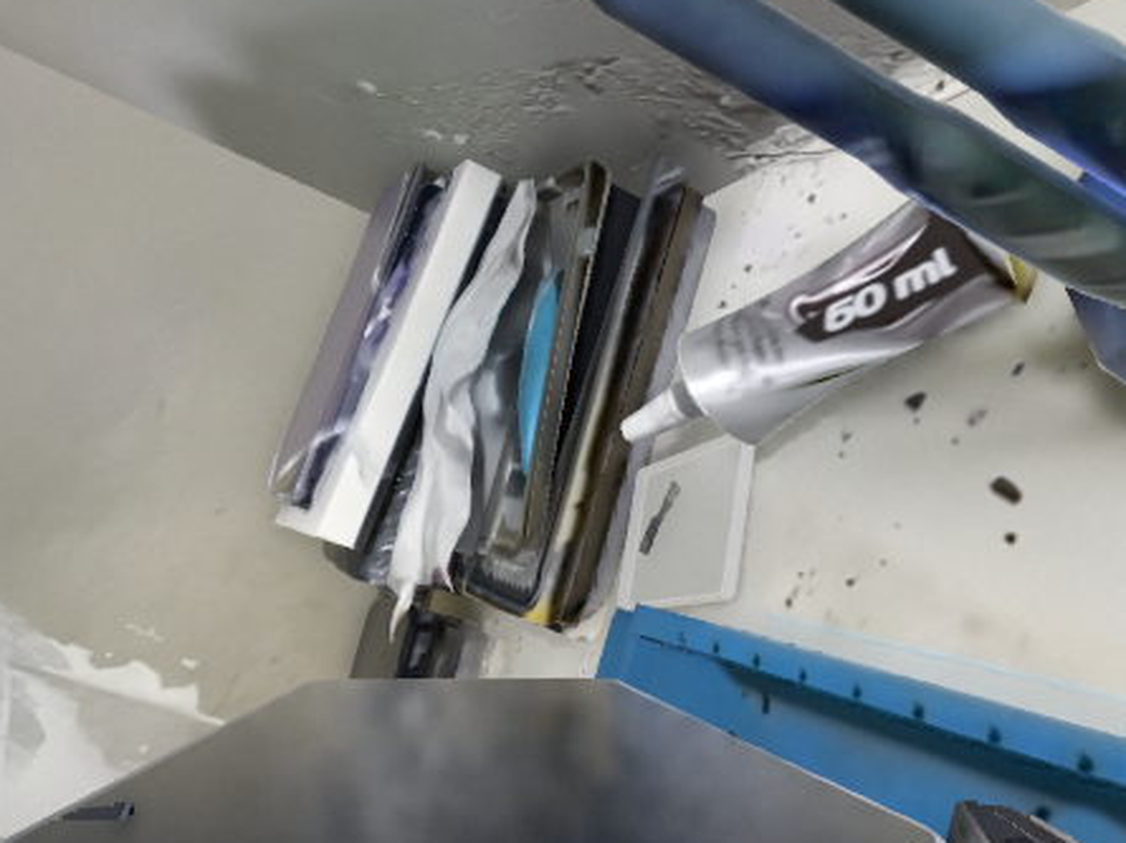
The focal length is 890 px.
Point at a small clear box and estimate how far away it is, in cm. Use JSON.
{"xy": [697, 505], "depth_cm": 25.4}
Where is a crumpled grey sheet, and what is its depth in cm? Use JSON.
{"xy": [441, 515], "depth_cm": 29.1}
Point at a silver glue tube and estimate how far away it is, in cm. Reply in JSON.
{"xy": [780, 358], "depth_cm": 21.6}
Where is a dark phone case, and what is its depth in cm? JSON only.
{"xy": [583, 216], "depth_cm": 28.2}
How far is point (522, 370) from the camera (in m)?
0.29
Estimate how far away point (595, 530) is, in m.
0.28
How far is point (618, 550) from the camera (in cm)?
28.2
